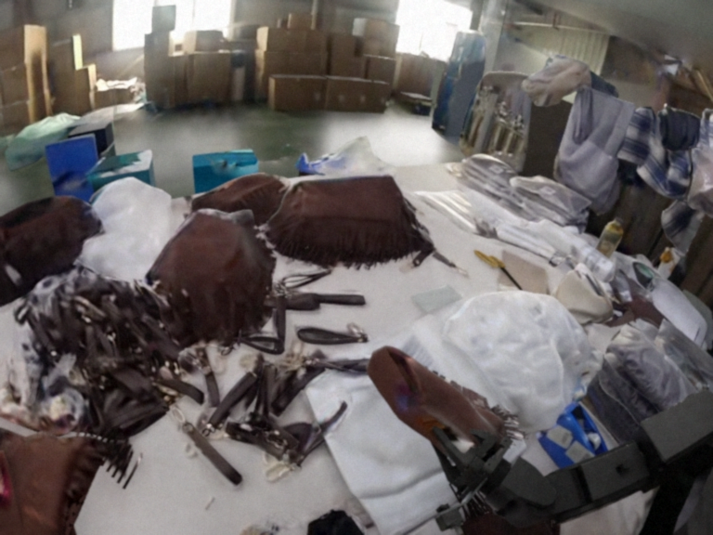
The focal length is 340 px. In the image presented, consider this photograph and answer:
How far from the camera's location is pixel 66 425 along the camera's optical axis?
40.9cm

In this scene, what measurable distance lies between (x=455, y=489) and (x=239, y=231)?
31.55 inches

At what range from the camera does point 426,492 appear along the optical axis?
0.48 meters

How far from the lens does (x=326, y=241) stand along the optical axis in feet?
3.09

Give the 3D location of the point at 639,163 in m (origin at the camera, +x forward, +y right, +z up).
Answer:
(1.065, 1.208, 0.446)

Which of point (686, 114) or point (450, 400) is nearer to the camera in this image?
point (450, 400)

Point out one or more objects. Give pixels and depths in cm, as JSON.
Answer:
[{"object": "beige cardboard sheet", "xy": [532, 280], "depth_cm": 103.1}]

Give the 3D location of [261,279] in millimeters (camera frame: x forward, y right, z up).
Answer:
(824, -235, -29)

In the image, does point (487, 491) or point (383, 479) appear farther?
point (383, 479)

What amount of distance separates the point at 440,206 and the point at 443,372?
2.667 feet

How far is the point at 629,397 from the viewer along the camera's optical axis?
535mm

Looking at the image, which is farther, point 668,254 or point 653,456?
point 668,254

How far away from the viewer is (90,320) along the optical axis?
0.59 m

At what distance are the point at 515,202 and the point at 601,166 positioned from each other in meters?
0.46

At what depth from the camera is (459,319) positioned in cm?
76.0

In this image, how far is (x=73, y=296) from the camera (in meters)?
0.62

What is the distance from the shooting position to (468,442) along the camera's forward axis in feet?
1.30

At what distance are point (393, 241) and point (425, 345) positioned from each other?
35.6cm
